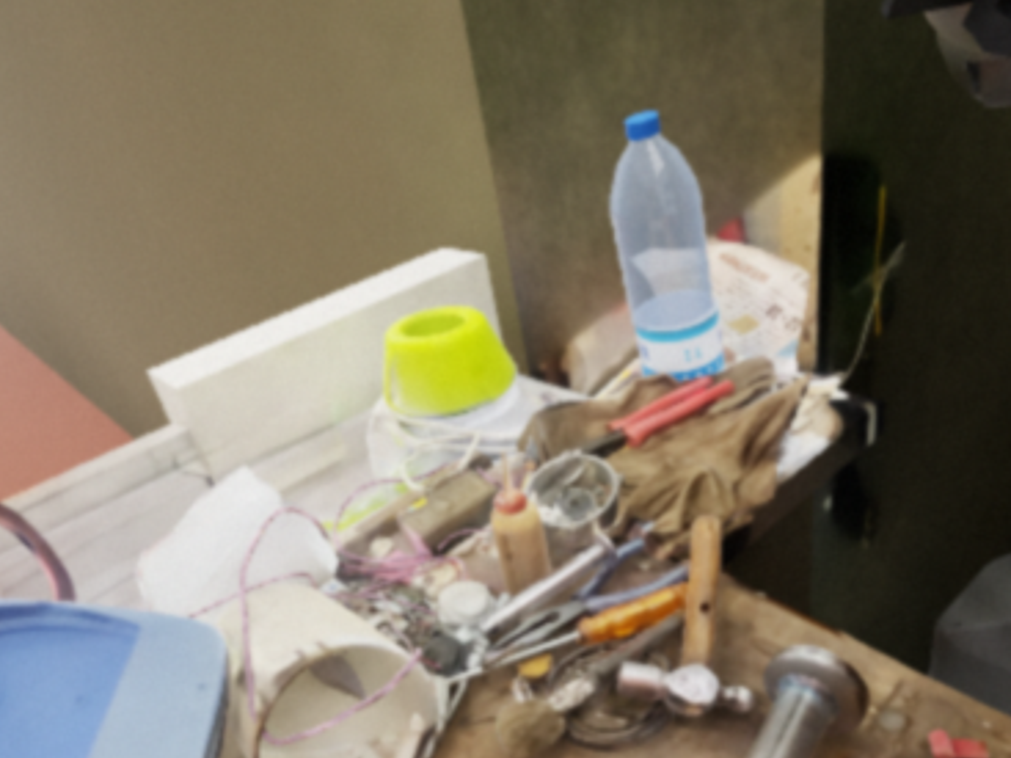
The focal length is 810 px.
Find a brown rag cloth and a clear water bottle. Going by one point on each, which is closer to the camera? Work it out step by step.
Brown rag cloth: at (701, 461), depth ≈ 69.9 cm
Clear water bottle: at (684, 351), depth ≈ 80.2 cm
Depths: 69.9 < 80.2
Closer: brown rag cloth
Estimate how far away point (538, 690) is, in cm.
57.2
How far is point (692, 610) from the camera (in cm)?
55.6
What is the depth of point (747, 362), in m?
0.817
